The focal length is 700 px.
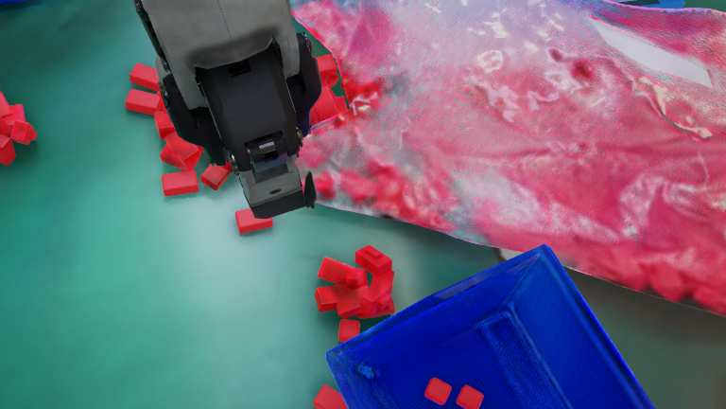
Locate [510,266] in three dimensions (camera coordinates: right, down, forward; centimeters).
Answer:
(7.7, 3.2, 36.6)

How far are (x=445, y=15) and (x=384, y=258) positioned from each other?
0.154 metres

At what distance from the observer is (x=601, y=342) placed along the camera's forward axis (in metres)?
0.353

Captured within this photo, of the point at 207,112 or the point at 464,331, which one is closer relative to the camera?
the point at 207,112

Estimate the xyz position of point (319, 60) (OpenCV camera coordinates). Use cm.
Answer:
(-2.8, -9.4, 45.9)

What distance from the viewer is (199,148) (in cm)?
43.8

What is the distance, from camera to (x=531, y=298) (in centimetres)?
39.2

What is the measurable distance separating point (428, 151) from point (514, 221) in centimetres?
6.7

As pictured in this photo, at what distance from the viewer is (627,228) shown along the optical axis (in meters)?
0.418

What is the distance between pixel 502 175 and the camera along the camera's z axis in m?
0.414

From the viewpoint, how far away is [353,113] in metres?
0.423

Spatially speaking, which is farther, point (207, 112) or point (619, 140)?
point (619, 140)

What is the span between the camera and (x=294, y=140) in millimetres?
215

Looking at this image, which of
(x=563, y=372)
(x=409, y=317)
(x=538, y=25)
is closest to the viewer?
(x=409, y=317)

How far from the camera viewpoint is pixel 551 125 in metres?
0.413

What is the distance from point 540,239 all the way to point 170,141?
234mm

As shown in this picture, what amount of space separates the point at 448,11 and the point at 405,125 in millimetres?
75
